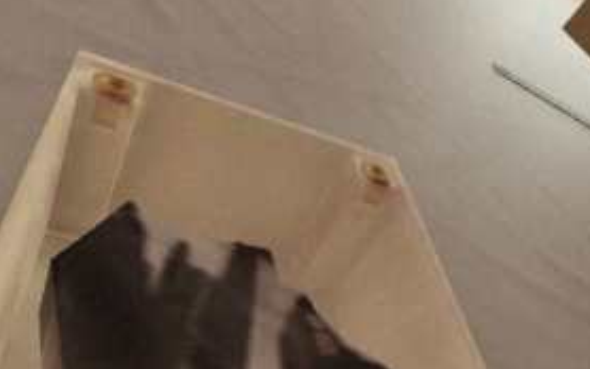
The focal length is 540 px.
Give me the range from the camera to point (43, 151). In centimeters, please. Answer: about 7.8 cm
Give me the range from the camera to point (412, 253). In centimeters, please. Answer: about 10.4 cm
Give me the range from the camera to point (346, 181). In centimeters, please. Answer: about 11.8 cm
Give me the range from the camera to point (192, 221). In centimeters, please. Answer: about 12.6 cm
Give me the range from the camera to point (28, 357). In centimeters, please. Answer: about 9.1 cm
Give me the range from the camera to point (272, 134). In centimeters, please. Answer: about 11.5 cm
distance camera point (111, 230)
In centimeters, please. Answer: about 9.2 cm
